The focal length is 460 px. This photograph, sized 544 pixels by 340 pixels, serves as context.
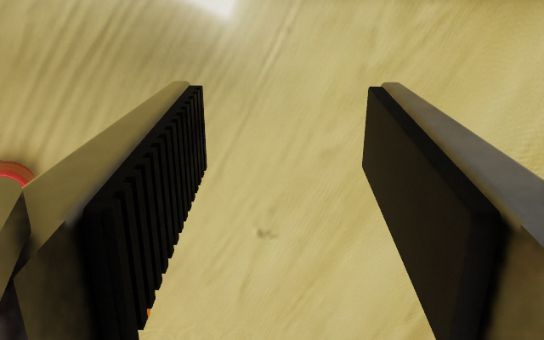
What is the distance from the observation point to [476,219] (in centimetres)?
4.8

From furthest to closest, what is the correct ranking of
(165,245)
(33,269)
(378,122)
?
(378,122) > (165,245) > (33,269)

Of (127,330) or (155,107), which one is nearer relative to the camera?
(127,330)

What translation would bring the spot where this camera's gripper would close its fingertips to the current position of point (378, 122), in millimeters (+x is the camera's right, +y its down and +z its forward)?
(19, 1, -16)

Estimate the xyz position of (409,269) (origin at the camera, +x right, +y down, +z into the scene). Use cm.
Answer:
(2.1, 1.5, 7.1)

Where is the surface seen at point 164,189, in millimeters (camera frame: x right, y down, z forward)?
(-17, 3, 71)

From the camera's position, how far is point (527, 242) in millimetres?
43

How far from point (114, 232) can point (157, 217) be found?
18mm

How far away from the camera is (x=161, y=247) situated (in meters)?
0.070

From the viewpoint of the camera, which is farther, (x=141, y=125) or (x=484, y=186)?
(x=141, y=125)

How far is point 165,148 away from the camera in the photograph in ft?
0.240

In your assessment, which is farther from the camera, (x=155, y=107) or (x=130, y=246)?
(x=155, y=107)

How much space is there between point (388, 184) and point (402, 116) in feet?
0.041

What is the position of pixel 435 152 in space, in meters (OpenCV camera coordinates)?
(0.023, -0.002, 0.065)

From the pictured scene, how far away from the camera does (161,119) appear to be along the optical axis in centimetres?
8.0

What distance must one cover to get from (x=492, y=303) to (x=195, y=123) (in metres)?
0.067

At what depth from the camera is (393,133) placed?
0.268ft

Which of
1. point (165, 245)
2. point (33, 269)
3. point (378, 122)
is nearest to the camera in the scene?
point (33, 269)

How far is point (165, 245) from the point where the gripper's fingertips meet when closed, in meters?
0.048

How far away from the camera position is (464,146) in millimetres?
65

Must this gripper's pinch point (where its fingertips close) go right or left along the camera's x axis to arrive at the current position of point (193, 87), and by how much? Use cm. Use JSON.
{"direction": "left", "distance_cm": 2.1}

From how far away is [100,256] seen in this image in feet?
0.166

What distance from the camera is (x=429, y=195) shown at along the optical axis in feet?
0.203

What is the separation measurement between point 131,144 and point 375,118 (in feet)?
0.174

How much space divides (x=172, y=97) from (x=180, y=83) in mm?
12
